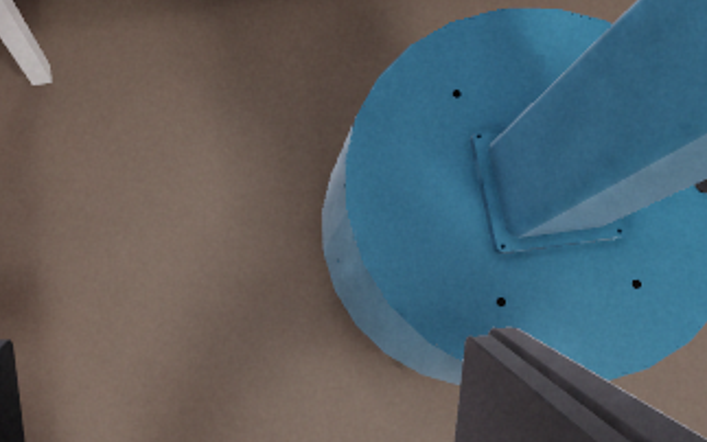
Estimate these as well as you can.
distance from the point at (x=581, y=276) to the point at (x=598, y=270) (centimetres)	3
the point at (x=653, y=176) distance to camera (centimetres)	65
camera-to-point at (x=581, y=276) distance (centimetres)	85
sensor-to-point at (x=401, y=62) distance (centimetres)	90
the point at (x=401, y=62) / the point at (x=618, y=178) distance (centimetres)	38
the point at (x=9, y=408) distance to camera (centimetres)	6
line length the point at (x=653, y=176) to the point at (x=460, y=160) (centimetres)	27
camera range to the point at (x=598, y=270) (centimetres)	86
